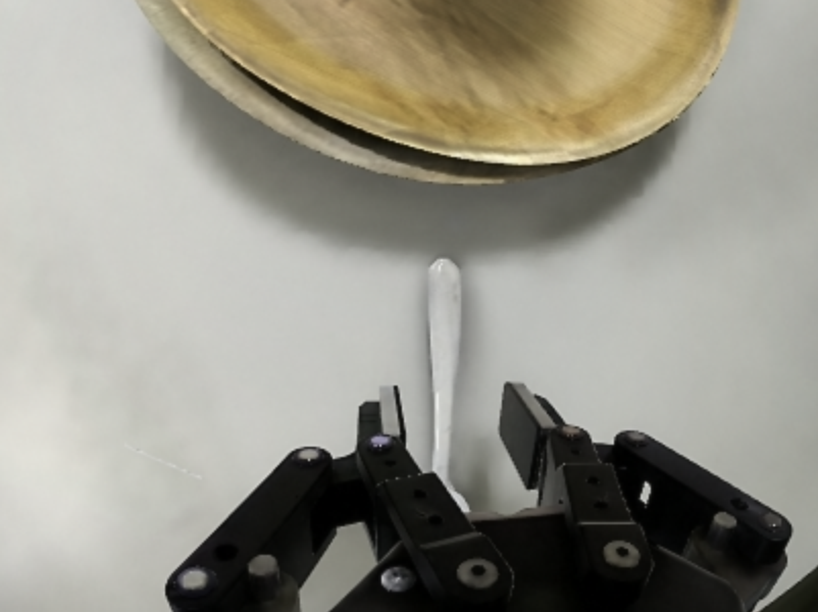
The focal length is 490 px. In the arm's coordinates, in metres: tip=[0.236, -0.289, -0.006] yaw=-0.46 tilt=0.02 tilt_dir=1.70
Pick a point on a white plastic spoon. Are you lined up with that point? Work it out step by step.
White plastic spoon: at (451, 333)
Where the gripper would land: (434, 366)
Gap right in the image ≈ 0.008 m
Gap up in the image ≈ 0.015 m
Image right, in the arm's axes = (cos(yaw), sin(yaw)) = (cos(-0.46), sin(-0.46)) = (0.896, -0.444)
Image up, in the arm's axes = (-sin(yaw), cos(yaw)) = (0.444, 0.896)
Move = gap right · image right + gap up · image up = 0.008 · (0.896, -0.444) + 0.015 · (0.444, 0.896) = (0.014, 0.010) m
Goal = tip + move = (0.236, -0.289) + (0.014, 0.010) = (0.250, -0.279) m
Distance to move = √(0.014² + 0.010²) = 0.017 m
Lined up (within 0.02 m)? 0.017 < 0.02, so yes
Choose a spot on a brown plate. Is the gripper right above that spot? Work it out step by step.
Brown plate: at (358, 145)
Where the gripper would land: (434, 366)
Gap right in the image ≈ -0.030 m
Gap up in the image ≈ 0.090 m
Image right, in the arm's axes = (cos(yaw), sin(yaw)) = (cos(-0.46), sin(-0.46)) = (0.896, -0.444)
Image up, in the arm's axes = (-sin(yaw), cos(yaw)) = (0.444, 0.896)
Move = gap right · image right + gap up · image up = -0.030 · (0.896, -0.444) + 0.090 · (0.444, 0.896) = (0.013, 0.094) m
Goal = tip + move = (0.236, -0.289) + (0.013, 0.094) = (0.249, -0.195) m
Distance to move = √(0.013² + 0.094²) = 0.095 m
Lined up (within 0.02 m)? 0.095 ≥ 0.02, so no
